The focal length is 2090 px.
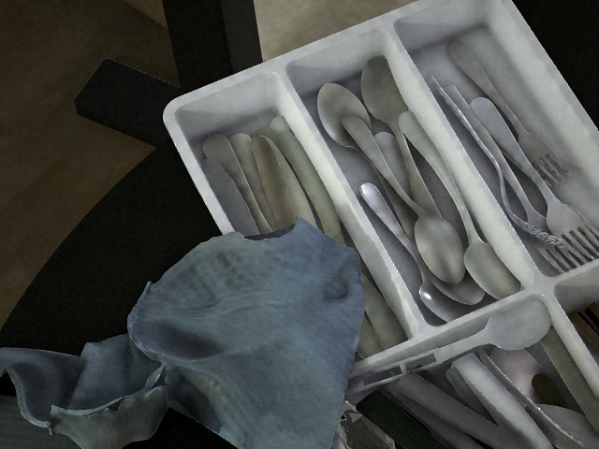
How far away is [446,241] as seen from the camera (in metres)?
1.555

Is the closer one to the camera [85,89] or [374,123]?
[374,123]

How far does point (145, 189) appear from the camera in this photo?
1.635m

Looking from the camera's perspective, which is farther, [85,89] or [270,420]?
[85,89]

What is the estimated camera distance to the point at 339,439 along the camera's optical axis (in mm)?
1449

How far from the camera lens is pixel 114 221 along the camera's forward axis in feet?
5.317

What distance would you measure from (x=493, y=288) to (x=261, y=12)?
1.178 metres

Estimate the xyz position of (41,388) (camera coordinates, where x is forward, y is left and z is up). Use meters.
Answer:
(1.480, 0.183, -0.116)

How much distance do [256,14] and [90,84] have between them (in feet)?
0.765

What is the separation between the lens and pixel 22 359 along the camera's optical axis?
150.3 centimetres

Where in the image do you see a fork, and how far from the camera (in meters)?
[458, 55], 1.672 meters

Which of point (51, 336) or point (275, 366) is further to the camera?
point (51, 336)

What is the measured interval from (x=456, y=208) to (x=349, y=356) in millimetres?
180

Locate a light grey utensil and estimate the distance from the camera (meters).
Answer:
(483, 383), 1.485 meters

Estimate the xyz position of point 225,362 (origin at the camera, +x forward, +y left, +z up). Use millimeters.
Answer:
(1458, 52, -96)

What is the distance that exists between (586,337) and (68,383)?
0.376 metres

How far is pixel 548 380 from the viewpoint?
1.497 metres

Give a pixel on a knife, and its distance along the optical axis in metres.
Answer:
(226, 191), 1.611 metres

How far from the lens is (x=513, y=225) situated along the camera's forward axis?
1582 mm

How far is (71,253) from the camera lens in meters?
1.608

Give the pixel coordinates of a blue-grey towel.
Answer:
[227,356]
